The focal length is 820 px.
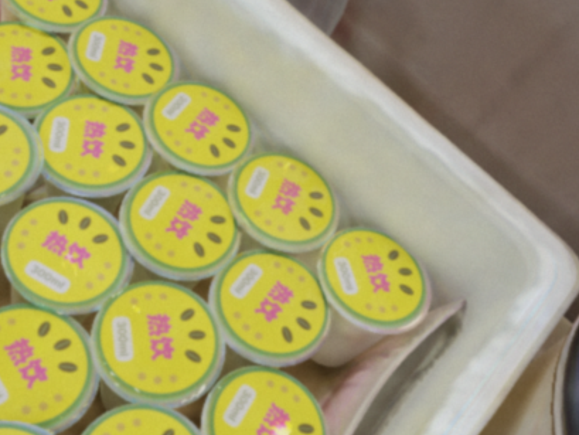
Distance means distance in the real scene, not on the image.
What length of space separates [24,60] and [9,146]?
0.282 ft

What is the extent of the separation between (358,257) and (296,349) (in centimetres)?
9.4

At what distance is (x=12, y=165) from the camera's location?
587 mm

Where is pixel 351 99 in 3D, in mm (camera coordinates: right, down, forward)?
(46, -87, 607)

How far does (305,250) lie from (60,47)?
0.851ft

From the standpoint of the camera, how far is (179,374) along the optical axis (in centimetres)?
55.2

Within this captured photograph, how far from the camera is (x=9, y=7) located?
2.127 feet

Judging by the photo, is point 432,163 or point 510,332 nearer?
point 510,332

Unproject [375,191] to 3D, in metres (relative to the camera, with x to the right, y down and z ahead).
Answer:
(0.067, -0.020, 0.646)

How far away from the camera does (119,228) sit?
60.0 centimetres

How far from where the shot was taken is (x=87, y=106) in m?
0.64

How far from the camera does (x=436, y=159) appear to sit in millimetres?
598

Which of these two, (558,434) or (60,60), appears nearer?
(558,434)

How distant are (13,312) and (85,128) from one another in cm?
16.0

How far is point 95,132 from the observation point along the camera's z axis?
0.63m

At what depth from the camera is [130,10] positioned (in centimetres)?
70.6

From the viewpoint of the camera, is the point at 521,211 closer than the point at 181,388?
No

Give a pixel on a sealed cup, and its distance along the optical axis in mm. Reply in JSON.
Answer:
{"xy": [247, 301], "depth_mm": 597}
